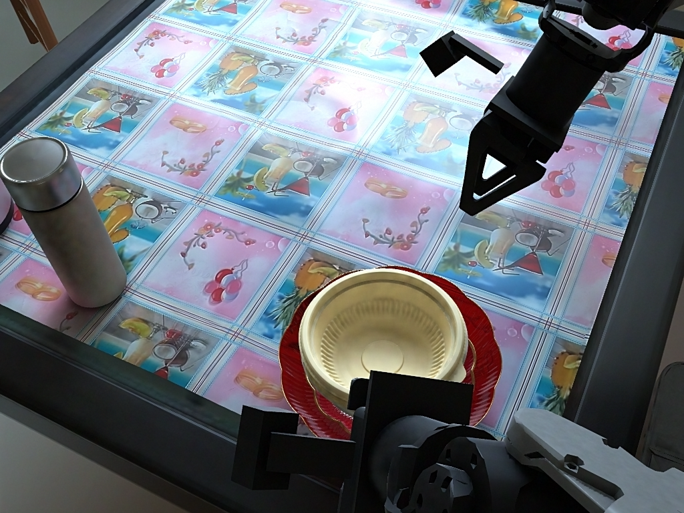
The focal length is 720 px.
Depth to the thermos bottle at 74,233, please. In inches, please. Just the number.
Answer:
28.0
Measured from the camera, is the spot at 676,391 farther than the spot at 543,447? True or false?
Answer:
true
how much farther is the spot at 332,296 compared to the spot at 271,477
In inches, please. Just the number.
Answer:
11.8
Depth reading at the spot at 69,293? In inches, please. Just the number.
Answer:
31.2
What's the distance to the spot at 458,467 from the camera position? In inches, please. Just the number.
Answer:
12.1
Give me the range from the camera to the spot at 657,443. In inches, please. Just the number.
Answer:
45.8
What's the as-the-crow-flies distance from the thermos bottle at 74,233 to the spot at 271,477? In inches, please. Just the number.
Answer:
16.4
